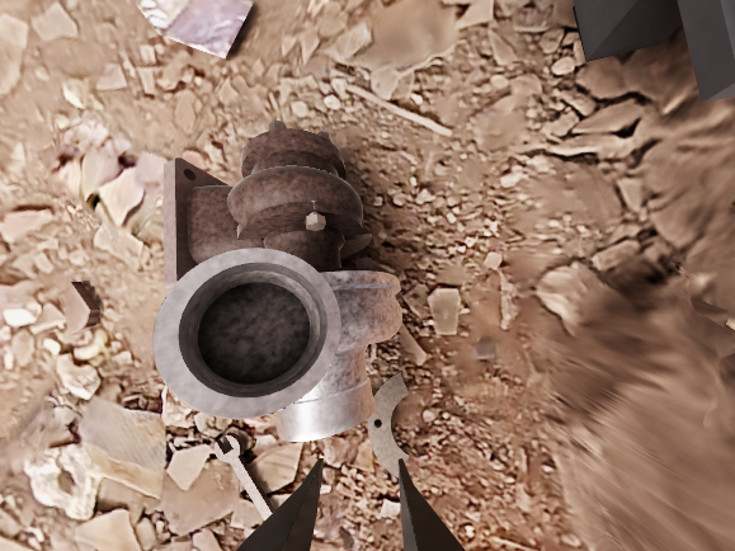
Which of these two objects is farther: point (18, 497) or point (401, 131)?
point (18, 497)

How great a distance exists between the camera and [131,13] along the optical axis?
0.254 metres

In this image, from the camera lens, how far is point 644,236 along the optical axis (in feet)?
0.521

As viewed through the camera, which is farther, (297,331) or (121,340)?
(121,340)

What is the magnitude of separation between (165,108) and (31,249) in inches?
7.85

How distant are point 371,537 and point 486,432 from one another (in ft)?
0.432

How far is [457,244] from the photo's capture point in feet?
0.664

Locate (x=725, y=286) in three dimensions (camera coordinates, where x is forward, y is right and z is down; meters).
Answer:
(0.138, 0.225, 0.007)

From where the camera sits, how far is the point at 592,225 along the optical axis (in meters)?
0.162

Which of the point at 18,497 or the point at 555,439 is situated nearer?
the point at 555,439

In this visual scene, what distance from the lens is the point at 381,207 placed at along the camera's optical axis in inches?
8.25

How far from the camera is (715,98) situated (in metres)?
0.099

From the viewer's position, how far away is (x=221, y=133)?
23.1cm

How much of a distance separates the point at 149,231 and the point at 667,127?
0.433 meters

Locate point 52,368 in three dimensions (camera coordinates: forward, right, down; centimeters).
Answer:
(24.4, -30.2, 9.1)

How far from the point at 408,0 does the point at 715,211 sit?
0.292 metres

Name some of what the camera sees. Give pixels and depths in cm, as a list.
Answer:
- small flat rectangular scrap (216, 10): 23.0 cm
- small grey wrench (239, 462): 20.2 cm
- pinkish-brown shard (83, 305): 23.0 cm
- curved grey metal plate (390, 458): 20.0 cm

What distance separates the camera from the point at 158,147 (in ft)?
0.778
